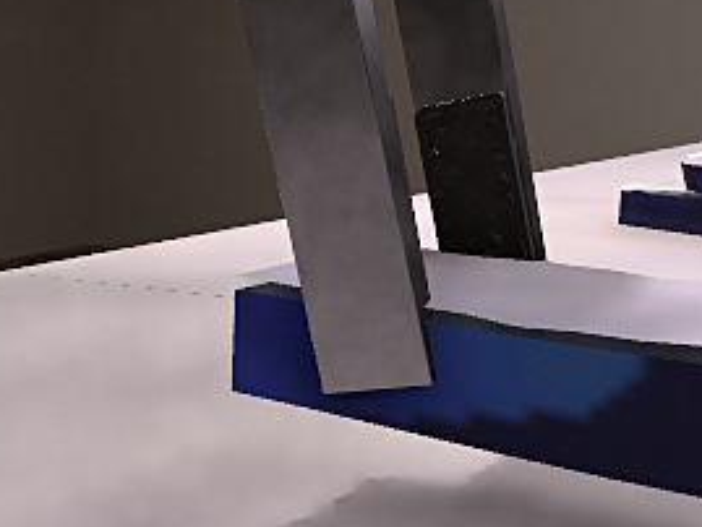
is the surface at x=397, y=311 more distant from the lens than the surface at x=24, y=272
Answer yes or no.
no
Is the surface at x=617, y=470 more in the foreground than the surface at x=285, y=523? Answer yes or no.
yes
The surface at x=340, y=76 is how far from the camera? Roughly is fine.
Close to 19 cm.
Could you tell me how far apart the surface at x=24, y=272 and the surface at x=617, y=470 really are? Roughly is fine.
42 cm or so.
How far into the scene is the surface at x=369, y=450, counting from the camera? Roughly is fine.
It's roughly 27 cm from the lens.
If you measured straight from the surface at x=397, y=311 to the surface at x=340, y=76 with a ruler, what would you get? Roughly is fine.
4 cm or so.
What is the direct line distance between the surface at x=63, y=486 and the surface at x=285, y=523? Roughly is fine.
It's about 6 cm.
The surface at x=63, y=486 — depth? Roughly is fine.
It's roughly 25 cm from the lens.
